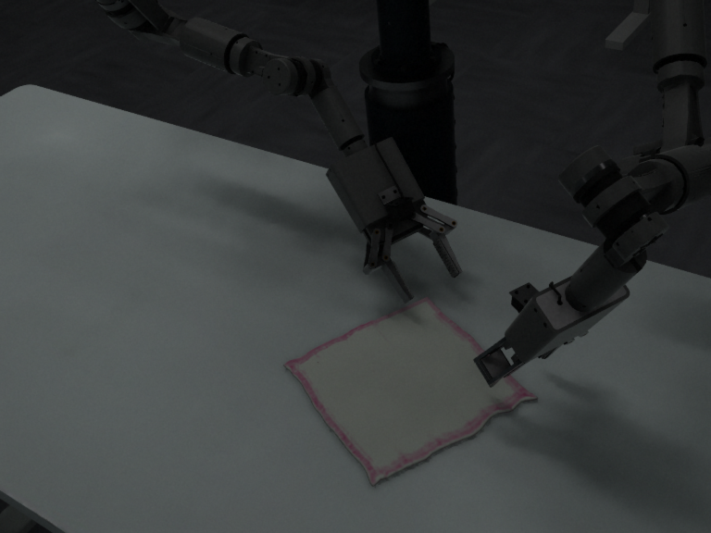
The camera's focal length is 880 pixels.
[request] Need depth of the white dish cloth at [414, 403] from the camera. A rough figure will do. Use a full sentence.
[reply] Measured from the camera, the white dish cloth at [414, 403] is 104 centimeters away.
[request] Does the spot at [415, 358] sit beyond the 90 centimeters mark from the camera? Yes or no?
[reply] Yes.
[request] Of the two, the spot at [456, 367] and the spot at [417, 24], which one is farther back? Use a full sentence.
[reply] Of the spot at [456, 367] and the spot at [417, 24], the one farther from the camera is the spot at [417, 24].
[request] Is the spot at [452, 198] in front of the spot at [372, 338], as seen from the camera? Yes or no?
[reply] No.
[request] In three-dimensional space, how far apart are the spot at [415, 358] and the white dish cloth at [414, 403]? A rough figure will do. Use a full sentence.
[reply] The distance separating the spot at [415, 358] and the white dish cloth at [414, 403] is roughly 8 centimeters.
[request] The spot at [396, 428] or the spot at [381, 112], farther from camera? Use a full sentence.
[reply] In terms of distance to the camera, between the spot at [396, 428] and the spot at [381, 112] the larger belongs to the spot at [381, 112].
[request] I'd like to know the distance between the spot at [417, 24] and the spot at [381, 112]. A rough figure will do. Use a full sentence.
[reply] Taking depth into account, the spot at [417, 24] and the spot at [381, 112] are 16 centimeters apart.
